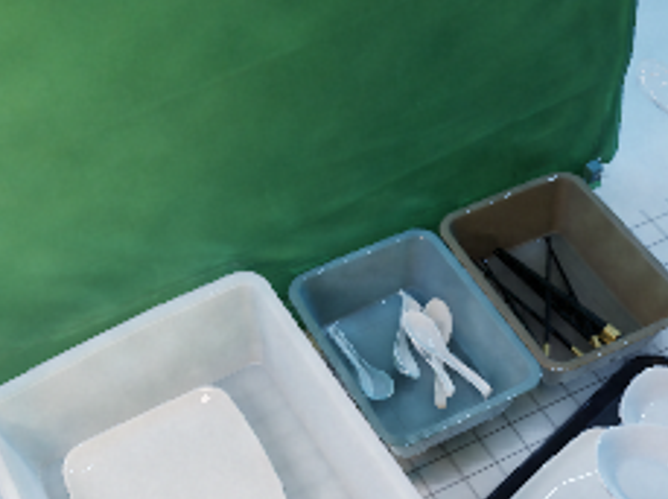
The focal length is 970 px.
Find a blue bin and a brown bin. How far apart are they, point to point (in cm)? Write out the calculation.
Blue bin: at (348, 293), depth ≈ 137.2 cm
Brown bin: at (538, 205), depth ≈ 142.2 cm
Difference across the image ≈ 30.8 cm
Depth difference = 142.2 - 137.2 = 5.0 cm
Total distance = √(difference across the image² + depth difference²) = √(30.8² + 5.0²) = 31.2 cm
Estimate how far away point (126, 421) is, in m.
1.258
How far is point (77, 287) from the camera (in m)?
1.211
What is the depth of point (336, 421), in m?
1.157
